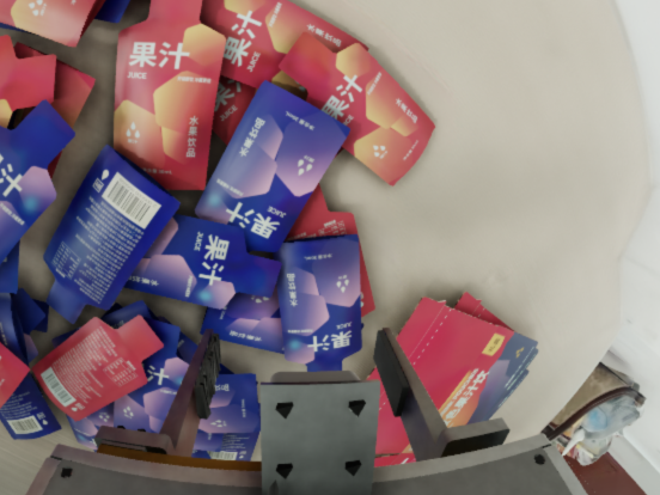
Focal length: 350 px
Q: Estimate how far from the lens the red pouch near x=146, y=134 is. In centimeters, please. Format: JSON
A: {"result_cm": 18.2}
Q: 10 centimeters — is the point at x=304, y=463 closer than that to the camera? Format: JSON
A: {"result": true}
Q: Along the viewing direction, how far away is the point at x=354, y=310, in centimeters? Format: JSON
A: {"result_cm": 27.3}
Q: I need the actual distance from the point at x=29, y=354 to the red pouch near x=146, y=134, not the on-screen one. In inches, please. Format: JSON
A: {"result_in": 7.9}
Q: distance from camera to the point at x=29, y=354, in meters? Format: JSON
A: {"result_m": 0.190}
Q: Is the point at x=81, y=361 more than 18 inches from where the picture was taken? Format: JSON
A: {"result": false}
